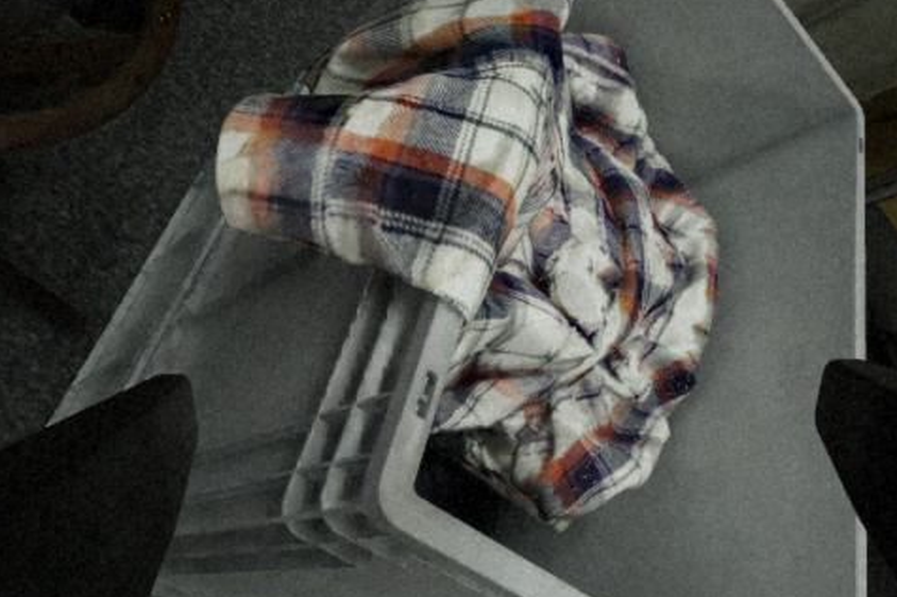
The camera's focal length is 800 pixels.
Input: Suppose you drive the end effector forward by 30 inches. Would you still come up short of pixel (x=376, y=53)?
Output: No.
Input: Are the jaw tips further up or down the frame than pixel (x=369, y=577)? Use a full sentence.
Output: In the frame, the jaw tips appear further up.
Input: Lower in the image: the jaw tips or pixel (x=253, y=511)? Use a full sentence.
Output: In the image, pixel (x=253, y=511) appears lower than the jaw tips.
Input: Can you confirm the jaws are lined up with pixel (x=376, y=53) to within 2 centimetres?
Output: No.
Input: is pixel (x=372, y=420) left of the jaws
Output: Yes.
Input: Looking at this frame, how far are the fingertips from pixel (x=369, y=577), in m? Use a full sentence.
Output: Measured from the fingertips, pixel (x=369, y=577) is 0.349 metres away.
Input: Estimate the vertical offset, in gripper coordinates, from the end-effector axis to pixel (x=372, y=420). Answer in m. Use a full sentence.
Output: In the gripper frame, the vertical correction needed to align with pixel (x=372, y=420) is 0.128 metres down.
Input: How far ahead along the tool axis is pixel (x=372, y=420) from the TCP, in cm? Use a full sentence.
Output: The forward offset of pixel (x=372, y=420) from the gripper's fingertips along the gripper's pointing direction is 21.3 centimetres.
